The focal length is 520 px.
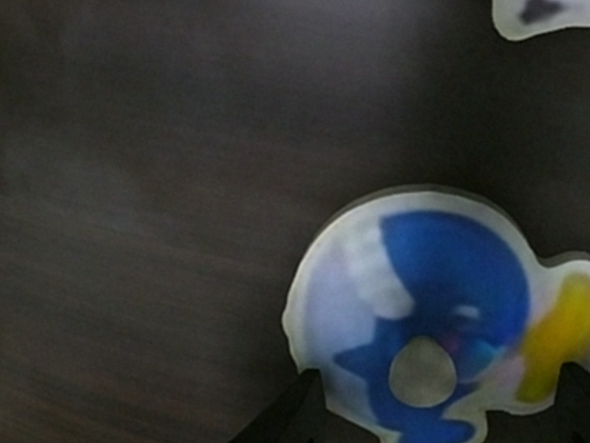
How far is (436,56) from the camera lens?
3.10 inches

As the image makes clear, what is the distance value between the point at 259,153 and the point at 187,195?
0.058 ft

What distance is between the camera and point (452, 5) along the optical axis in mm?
74

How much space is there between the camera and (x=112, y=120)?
9.7 cm

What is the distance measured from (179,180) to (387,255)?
1.65 inches

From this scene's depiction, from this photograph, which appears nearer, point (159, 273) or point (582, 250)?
point (582, 250)

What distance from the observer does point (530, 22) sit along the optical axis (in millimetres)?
70

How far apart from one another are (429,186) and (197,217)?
0.045 m

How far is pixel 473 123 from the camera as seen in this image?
0.083 m

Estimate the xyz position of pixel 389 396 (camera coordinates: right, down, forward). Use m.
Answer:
(0.019, 0.039, 0.111)

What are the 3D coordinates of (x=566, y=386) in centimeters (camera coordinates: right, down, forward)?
(5.3, 3.5, 9.2)

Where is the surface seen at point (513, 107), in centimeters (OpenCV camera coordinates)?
(3.6, -1.9, 8.0)

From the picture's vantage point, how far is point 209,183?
0.324 feet

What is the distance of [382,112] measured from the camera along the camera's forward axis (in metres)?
0.085

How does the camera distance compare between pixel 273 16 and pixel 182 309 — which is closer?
pixel 273 16

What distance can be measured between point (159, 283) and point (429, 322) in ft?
0.190

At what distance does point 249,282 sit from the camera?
0.353ft

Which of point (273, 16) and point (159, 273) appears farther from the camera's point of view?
point (159, 273)

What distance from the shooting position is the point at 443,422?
113mm

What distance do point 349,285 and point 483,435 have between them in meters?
0.054

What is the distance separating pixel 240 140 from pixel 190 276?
0.033 metres
